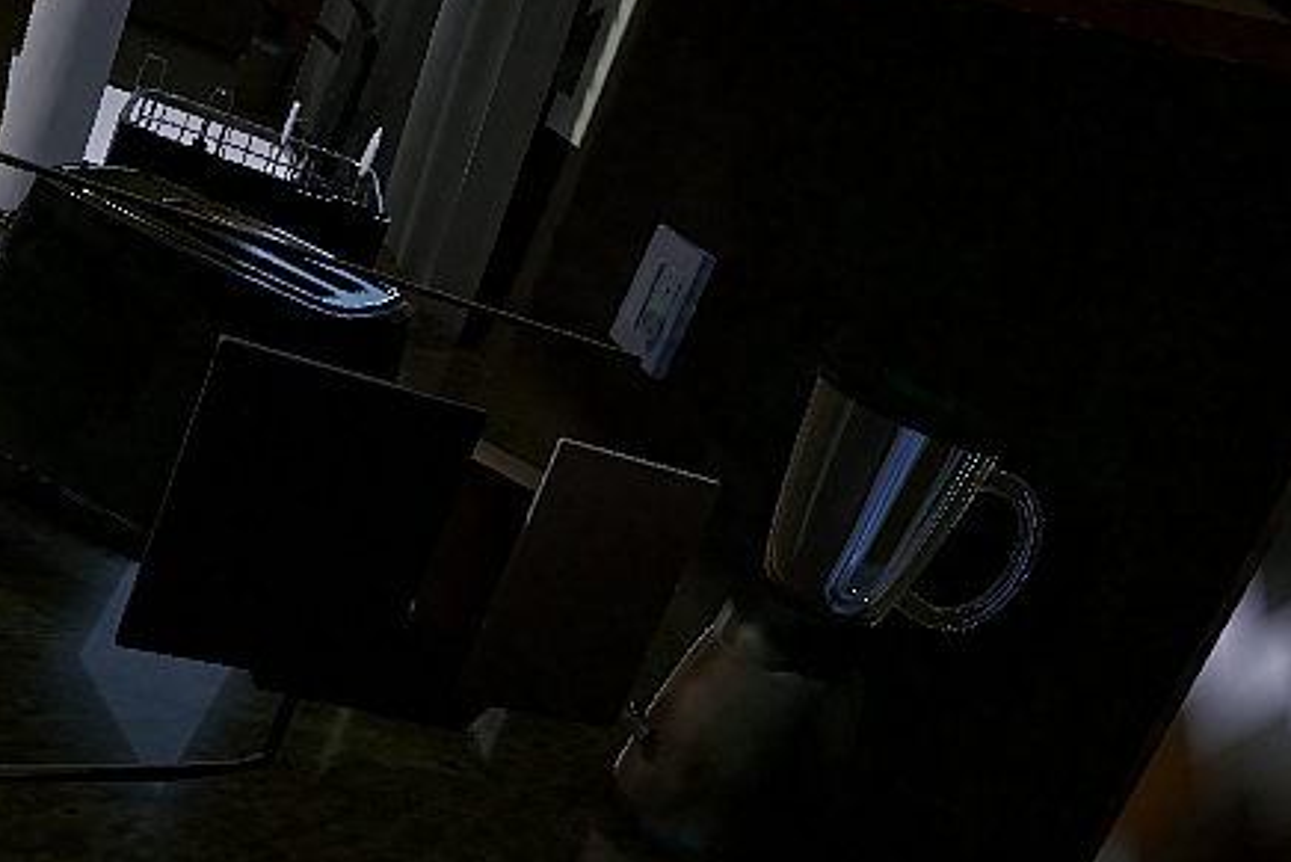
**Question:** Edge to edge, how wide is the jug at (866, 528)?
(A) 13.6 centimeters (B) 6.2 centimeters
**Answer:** (A) 13.6 centimeters

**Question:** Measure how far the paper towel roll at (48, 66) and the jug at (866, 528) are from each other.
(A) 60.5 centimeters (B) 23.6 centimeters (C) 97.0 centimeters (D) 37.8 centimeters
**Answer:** (C) 97.0 centimeters

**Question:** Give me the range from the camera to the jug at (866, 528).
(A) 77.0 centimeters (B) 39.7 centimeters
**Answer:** (A) 77.0 centimeters

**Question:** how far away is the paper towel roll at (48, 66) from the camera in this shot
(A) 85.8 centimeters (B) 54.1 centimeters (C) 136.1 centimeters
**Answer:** (C) 136.1 centimeters

